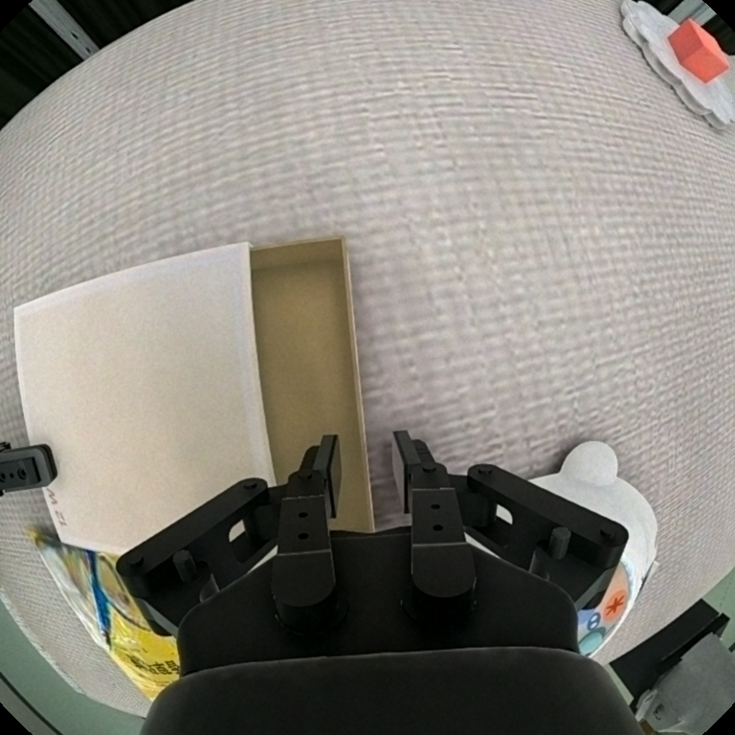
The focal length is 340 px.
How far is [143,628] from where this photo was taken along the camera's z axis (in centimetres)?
17.0

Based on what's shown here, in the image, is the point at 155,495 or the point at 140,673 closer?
the point at 155,495

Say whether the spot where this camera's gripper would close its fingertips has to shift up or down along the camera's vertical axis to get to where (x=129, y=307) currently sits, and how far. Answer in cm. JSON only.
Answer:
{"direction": "up", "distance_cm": 6.8}

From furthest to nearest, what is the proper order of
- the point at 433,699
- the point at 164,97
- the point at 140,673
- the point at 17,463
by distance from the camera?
the point at 140,673, the point at 164,97, the point at 17,463, the point at 433,699

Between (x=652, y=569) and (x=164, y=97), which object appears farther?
(x=652, y=569)

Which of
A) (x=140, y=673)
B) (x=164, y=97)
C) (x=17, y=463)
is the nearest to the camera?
(x=17, y=463)

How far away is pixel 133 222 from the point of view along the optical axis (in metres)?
0.165

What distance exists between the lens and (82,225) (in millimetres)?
163

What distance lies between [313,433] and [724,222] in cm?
39.7

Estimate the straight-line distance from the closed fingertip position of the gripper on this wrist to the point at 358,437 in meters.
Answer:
0.024

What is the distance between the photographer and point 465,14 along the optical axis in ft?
0.505

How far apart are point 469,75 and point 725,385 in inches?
12.84

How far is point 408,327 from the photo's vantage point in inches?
6.87

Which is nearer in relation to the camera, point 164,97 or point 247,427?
point 247,427

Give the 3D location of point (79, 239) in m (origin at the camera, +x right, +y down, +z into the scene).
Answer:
(-0.196, -0.087, 0.164)

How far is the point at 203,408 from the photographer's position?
0.134 metres

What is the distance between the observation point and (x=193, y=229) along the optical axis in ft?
0.548

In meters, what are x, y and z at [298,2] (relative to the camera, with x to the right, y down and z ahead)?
(-0.053, -0.279, 0.150)

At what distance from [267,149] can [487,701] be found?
222 millimetres

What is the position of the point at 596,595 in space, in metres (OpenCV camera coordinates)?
(0.061, 0.060, 0.062)

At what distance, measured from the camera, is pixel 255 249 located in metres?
0.131

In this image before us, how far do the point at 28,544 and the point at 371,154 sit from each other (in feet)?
1.462

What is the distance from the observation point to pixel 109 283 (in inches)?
5.06

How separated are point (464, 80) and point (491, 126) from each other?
40 mm

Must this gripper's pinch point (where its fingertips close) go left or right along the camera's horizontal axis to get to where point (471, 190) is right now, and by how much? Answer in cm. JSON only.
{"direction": "right", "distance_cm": 5.9}

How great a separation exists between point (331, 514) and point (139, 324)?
0.117m

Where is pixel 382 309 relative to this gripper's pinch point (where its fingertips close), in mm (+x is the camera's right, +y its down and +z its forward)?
(8, -70, 23)
